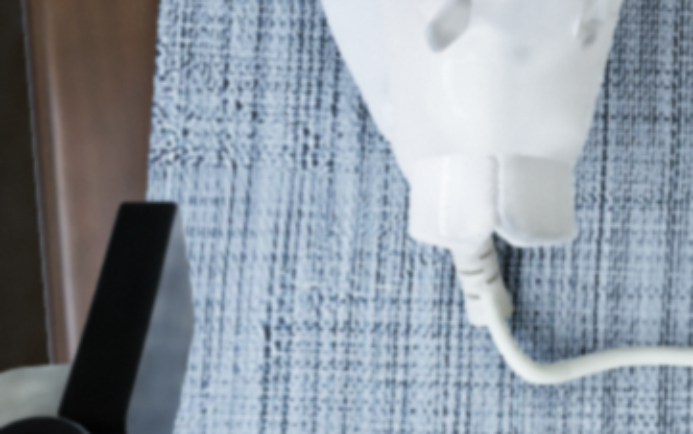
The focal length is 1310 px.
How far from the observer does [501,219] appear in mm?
196

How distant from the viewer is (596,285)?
0.351m

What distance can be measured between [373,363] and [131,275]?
0.685 ft

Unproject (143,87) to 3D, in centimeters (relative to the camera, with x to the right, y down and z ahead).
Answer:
(-5.5, -3.5, 35.7)

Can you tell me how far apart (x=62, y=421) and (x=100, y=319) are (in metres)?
0.017

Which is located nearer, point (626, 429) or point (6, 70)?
point (626, 429)

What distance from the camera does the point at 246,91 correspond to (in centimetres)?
35.3

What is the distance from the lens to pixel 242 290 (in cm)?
35.2

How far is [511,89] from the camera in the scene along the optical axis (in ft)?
0.611

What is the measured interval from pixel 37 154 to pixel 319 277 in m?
0.085

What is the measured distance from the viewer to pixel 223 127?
0.352 meters

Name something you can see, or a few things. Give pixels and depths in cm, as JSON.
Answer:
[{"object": "iron power cord", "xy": [503, 340], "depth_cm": 34.0}]

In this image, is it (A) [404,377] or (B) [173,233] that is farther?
(A) [404,377]

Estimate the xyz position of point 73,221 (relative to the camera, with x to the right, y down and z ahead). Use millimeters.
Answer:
(-73, 1, 356)

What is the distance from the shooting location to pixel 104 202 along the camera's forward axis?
14.02 inches

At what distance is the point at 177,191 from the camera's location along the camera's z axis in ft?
1.151

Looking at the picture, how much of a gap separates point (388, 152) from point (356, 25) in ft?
0.136
